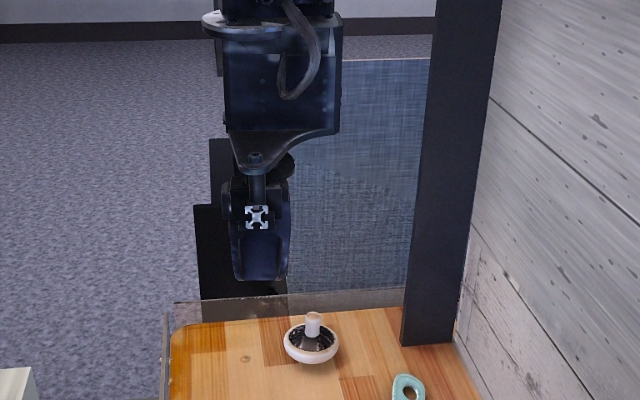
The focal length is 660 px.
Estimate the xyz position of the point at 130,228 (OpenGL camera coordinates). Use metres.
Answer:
(-0.521, -0.079, -1.802)

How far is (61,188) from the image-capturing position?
2.004 meters

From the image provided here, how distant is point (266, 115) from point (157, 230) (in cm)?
157.8

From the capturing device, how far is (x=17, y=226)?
5.911 ft

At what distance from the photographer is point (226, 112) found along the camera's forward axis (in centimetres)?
28.2

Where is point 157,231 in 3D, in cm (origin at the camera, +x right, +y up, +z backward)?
(-44.5, -8.5, -179.3)

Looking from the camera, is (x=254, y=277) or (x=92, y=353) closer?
(x=254, y=277)

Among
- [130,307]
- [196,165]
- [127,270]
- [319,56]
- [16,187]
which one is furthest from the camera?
[196,165]

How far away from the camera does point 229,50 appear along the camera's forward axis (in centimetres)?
26.7

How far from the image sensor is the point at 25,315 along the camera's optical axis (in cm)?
146.1

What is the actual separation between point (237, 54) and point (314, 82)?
0.034m

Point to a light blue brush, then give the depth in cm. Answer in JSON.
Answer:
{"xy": [400, 381], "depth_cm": 54.3}

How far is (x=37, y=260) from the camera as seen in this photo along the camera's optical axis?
165.5 cm

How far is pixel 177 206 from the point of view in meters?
1.920

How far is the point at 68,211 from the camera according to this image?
1.881 meters

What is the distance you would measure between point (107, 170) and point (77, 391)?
100.4 cm

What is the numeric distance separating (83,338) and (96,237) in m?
0.420

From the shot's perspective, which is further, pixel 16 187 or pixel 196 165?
pixel 196 165
